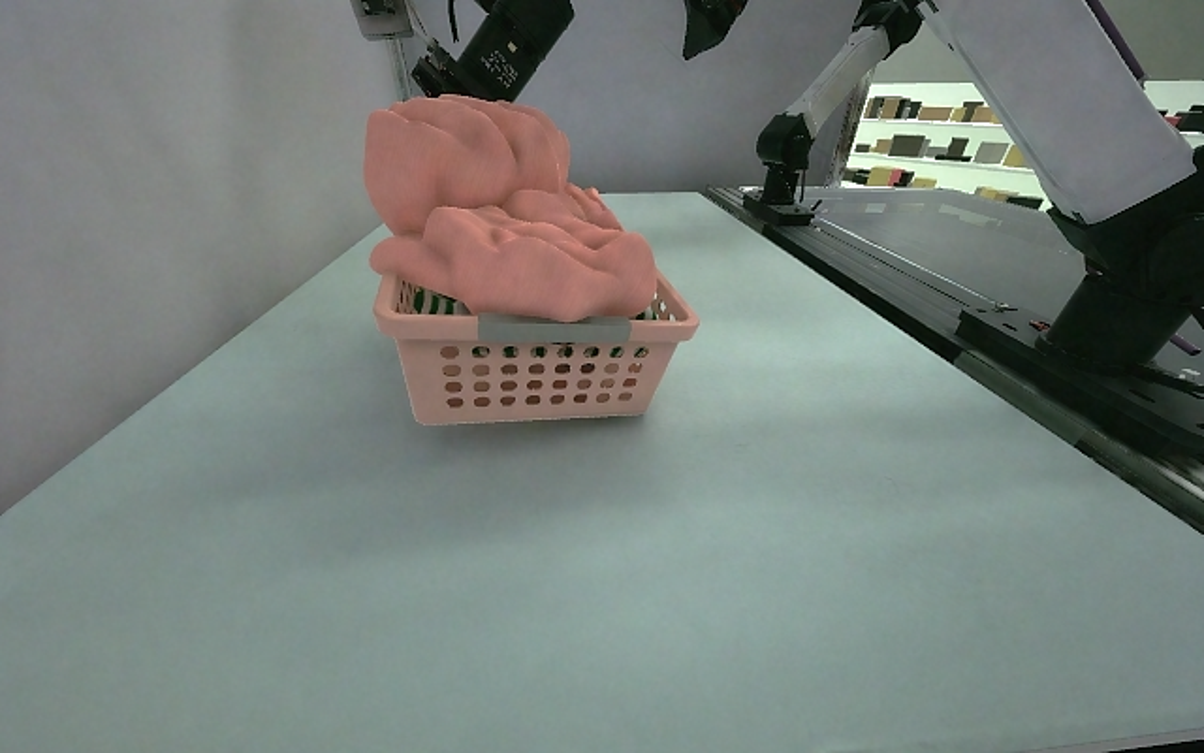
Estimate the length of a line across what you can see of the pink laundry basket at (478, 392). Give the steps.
True size ≈ 17.4 cm
Opposite edges: (397, 347), (676, 347)
Apparent size = 676 − 397 = 279 px
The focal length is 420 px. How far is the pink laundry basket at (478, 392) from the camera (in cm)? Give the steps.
Depth = focal length × true size ÷ apparent size = 420 × 17.4 ÷ 279 = 26.2 cm
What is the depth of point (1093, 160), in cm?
28.1
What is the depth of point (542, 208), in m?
0.28
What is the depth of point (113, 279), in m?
0.33
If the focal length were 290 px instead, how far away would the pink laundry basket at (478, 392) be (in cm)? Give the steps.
Depth = focal length × true size ÷ apparent size = 290 × 17.4 ÷ 279 = 18.1 cm
